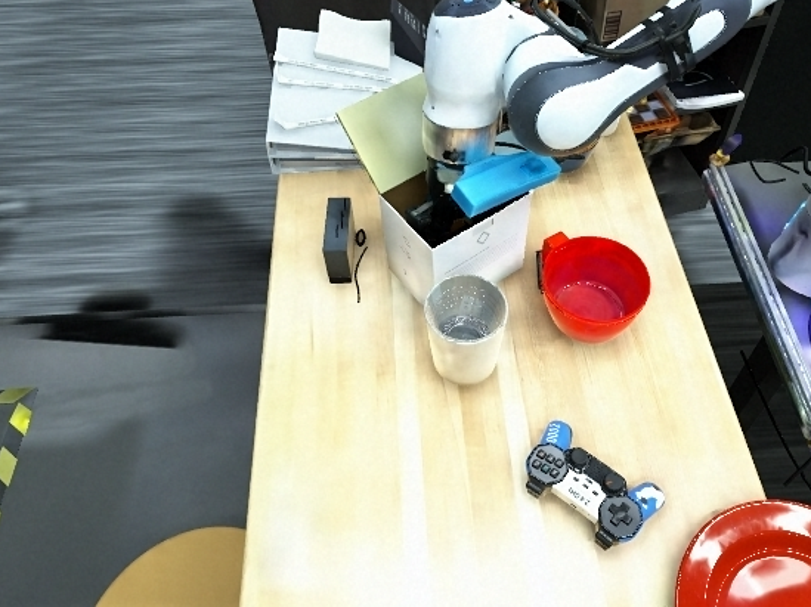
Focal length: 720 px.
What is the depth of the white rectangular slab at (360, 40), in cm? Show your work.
Real size ~ 12.6 cm
Edge pixels: (318, 34), (389, 45)
Apparent size = sqrt((389 - 318)**2 + (45 - 34)**2) = 72 px
Depth = focal length * real size / apparent size = 720 * 12.6 / 72 = 126.0 cm
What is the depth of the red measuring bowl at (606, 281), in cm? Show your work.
Real size ~ 14.4 cm
Edge pixels: (585, 342), (601, 236)
Apparent size = sqrt((601 - 585)**2 + (342 - 236)**2) = 107 px
Depth = focal length * real size / apparent size = 720 * 14.4 / 107 = 96.9 cm
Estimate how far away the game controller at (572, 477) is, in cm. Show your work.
Real size ~ 14.0 cm
Edge pixels: (531, 449), (642, 525)
Apparent size = sqrt((642 - 531)**2 + (525 - 449)**2) = 135 px
Depth = focal length * real size / apparent size = 720 * 14.0 / 135 = 74.7 cm
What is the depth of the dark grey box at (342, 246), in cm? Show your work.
Real size ~ 12.0 cm
Edge pixels: (339, 283), (348, 197)
Apparent size = sqrt((348 - 339)**2 + (283 - 197)**2) = 86 px
Depth = focal length * real size / apparent size = 720 * 12.0 / 86 = 100.5 cm
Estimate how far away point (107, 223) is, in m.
2.388
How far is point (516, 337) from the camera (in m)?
0.951
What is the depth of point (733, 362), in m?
2.070
